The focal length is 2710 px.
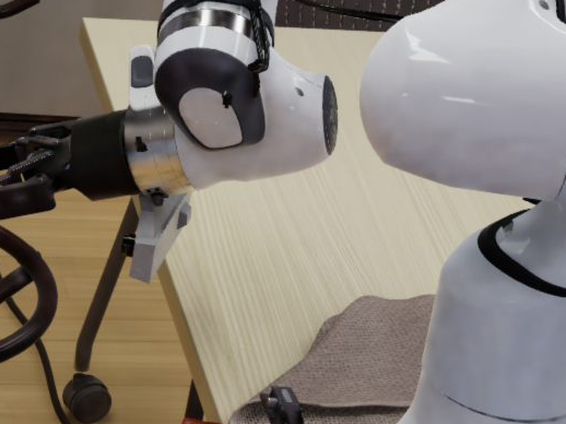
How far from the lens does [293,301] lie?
252.9 cm

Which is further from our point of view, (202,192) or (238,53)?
(202,192)

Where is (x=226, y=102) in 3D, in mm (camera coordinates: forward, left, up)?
(2155, 45, 87)

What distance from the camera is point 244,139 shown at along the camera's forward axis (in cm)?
225.7

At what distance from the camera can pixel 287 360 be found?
243.2cm

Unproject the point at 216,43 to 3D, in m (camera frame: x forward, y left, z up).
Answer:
(2.219, 0.054, 0.138)

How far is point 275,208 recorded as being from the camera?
8.829 feet

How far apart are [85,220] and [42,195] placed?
1765 mm

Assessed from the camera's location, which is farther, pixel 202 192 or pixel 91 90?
pixel 91 90

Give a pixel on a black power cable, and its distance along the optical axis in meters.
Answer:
(65, 422), 3.556 meters

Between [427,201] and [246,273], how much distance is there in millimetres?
271

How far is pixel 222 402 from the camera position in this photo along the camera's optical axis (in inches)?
92.58

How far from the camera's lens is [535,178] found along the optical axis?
1666 mm

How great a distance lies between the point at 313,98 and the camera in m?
2.273

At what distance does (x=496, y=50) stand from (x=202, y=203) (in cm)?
105.1

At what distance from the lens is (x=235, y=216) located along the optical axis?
8.735 feet

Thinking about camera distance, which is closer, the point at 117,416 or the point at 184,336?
the point at 184,336

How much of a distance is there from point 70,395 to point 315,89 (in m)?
1.369
